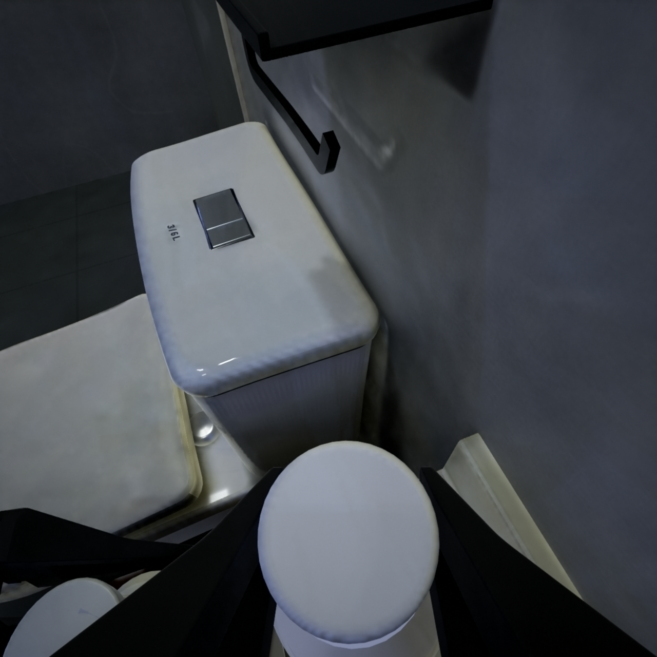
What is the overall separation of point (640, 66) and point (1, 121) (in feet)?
6.05

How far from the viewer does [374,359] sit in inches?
16.41

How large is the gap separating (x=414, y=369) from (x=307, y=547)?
252 mm

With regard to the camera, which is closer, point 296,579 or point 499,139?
point 296,579

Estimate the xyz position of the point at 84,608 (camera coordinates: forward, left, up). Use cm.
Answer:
(10.9, 6.6, -7.6)

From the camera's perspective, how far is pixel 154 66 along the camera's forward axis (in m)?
1.39

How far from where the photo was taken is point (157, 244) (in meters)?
0.40

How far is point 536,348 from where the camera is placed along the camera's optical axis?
6.23 inches

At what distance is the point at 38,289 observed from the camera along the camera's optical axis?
1.27 m

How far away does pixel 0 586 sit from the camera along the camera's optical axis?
0.510 ft

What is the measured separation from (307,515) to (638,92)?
0.12 metres

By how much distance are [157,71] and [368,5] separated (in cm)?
162.9

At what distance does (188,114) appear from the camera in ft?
5.07

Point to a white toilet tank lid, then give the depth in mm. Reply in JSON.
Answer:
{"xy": [293, 307], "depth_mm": 342}

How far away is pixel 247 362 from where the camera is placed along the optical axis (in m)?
0.31

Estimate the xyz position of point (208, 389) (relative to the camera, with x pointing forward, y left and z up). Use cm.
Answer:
(31.2, 9.4, -4.7)

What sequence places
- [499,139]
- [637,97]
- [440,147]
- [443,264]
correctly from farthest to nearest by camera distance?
1. [443,264]
2. [440,147]
3. [499,139]
4. [637,97]

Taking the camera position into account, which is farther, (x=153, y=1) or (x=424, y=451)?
(x=153, y=1)

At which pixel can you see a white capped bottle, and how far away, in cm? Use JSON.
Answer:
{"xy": [331, 532], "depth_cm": 6.5}
